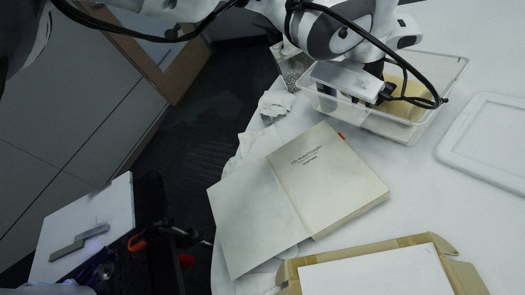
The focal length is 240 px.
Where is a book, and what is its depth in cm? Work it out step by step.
Position in the image: (265, 199)
Opposite edges: (219, 239), (359, 157)
Apparent span = √((359 − 219)² + (239 − 157)²) = 162 px
Physical span ≈ 36.3 cm
Distance from the camera = focal length × physical span / apparent span = 240 × 36.3 / 162 = 53.8 cm
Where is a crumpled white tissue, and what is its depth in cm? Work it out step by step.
Position in the image: (270, 99)
Opposite edges: (258, 107), (290, 107)
Apparent span = 290 − 258 = 32 px
Physical span ≈ 10.2 cm
Distance from the camera = focal length × physical span / apparent span = 240 × 10.2 / 32 = 76.5 cm
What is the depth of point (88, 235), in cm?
55.0
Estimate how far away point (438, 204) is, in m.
0.457
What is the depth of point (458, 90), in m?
0.577
